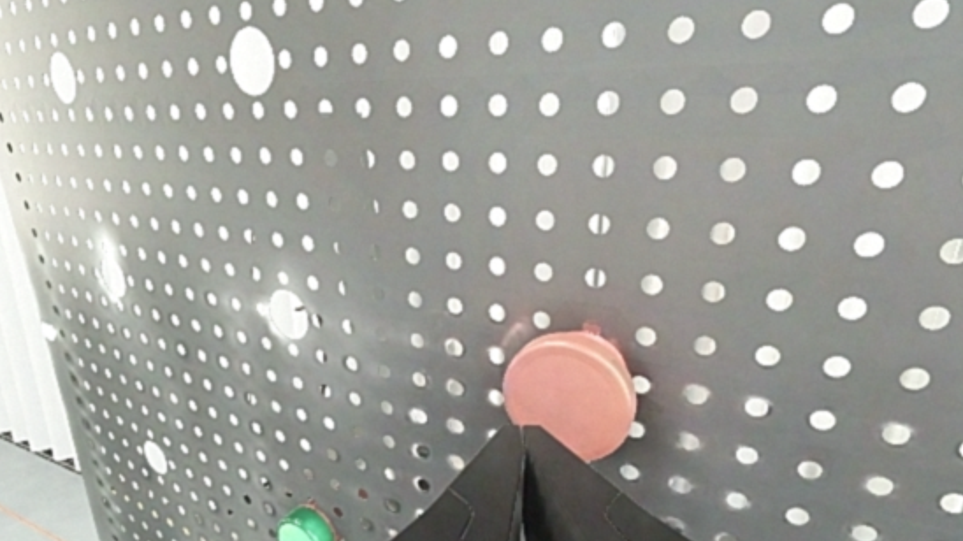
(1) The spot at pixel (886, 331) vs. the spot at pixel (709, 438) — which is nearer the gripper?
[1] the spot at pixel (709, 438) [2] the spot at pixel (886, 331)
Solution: [1] the spot at pixel (709, 438)
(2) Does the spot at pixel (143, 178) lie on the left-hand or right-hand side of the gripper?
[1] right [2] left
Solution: [2] left
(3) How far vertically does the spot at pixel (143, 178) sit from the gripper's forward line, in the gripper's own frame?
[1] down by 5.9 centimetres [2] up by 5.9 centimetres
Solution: [2] up by 5.9 centimetres
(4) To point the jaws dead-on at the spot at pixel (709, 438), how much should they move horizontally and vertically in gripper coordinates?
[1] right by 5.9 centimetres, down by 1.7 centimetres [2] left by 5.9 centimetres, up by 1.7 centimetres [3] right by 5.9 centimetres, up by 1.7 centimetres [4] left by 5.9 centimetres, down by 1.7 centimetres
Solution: [1] right by 5.9 centimetres, down by 1.7 centimetres
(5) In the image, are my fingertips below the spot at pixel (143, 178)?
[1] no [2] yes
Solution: [2] yes
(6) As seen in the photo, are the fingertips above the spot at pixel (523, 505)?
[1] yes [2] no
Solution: [1] yes
